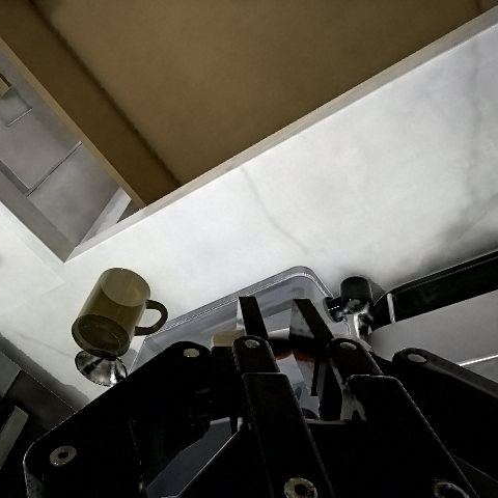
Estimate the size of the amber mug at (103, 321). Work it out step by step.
True size ~ 10.9 cm
Edge pixels: (75, 342), (149, 287)
Apparent size = sqrt((149 - 75)**2 + (342 - 287)**2) = 92 px
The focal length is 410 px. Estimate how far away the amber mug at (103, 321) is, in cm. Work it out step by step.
Depth = focal length * true size / apparent size = 410 * 10.9 / 92 = 48.6 cm
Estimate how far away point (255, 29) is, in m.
0.508
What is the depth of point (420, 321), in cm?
37.9
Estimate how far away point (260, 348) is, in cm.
12.5
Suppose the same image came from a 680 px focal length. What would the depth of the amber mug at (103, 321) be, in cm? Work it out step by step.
Depth = focal length * true size / apparent size = 680 * 10.9 / 92 = 80.6 cm
